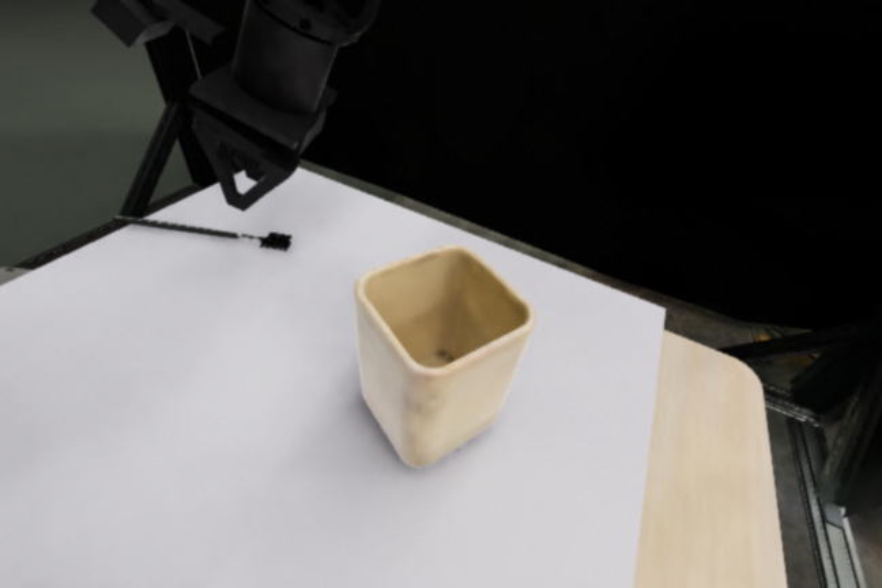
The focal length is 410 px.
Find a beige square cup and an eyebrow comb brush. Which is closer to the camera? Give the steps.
Beige square cup: at (428, 396), depth ≈ 19.9 cm
Eyebrow comb brush: at (279, 241), depth ≈ 39.5 cm
Compare the depths: 19.9 < 39.5
Closer to the camera: beige square cup
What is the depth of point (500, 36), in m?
1.23
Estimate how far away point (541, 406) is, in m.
0.31
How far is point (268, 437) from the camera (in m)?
0.27
